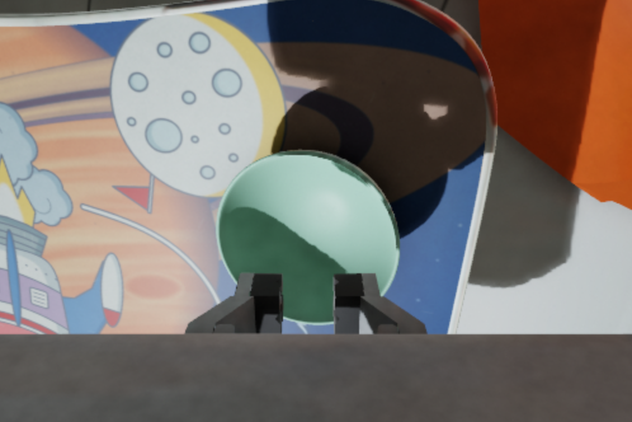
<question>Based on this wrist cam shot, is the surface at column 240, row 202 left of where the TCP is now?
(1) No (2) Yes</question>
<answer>2</answer>
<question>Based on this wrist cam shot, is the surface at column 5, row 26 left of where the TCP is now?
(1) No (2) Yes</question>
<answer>2</answer>
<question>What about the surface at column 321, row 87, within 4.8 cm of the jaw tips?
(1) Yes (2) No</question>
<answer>2</answer>
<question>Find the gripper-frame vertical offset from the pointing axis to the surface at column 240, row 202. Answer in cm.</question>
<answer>up 1.3 cm</answer>
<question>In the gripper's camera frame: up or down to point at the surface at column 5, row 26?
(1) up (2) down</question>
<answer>1</answer>
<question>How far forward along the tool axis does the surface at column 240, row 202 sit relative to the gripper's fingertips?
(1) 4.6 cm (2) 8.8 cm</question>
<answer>1</answer>
